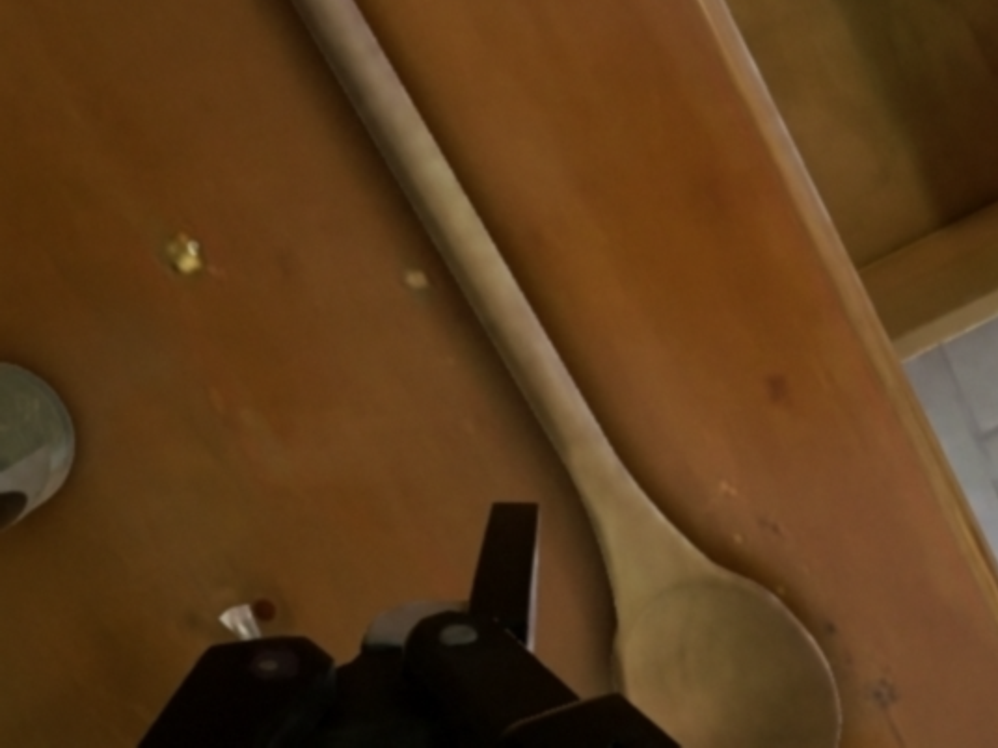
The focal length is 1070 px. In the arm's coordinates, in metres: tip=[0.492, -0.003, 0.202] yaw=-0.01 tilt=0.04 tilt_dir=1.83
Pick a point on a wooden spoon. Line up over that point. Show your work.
Wooden spoon: at (687, 665)
Spot straight below the gripper: (703, 364)
Offset right in the picture ≈ 0.001 m
Offset up in the picture ≈ -0.083 m
Picture right, in the arm's axes = (cos(yaw), sin(yaw)) = (cos(-0.01), sin(-0.01)) = (1.000, -0.010)
Picture up, in the arm's axes = (-sin(yaw), cos(yaw)) = (0.010, 1.000)
Move = offset right × picture right + offset up × picture up = 0.001 × (1.000, -0.010) + (-0.083) × (0.010, 1.000) = (0.000, -0.083) m
Target = tip + move = (0.492, -0.003) + (0.000, -0.083) = (0.492, -0.086) m
Length of the move = √(0.000² + (-0.083)²) = 0.083 m
Lined up already (within 0.02 m)? 0.083 ≥ 0.02, so no
